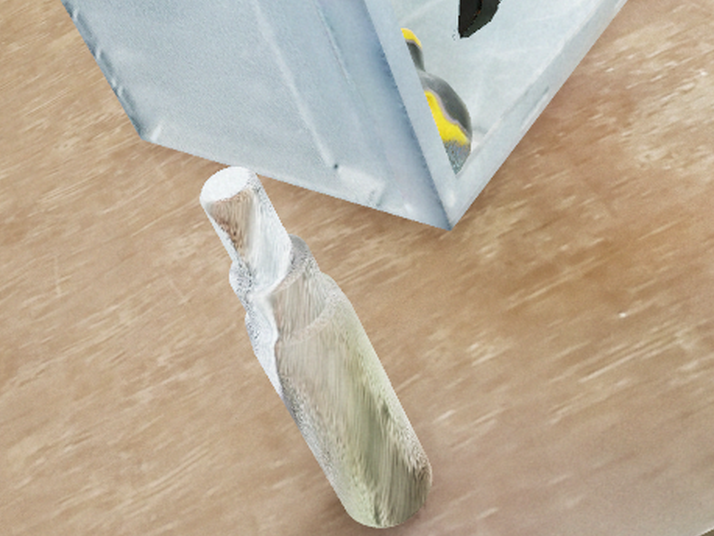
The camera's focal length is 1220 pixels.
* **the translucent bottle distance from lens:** 30.9 cm
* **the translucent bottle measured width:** 2.7 cm
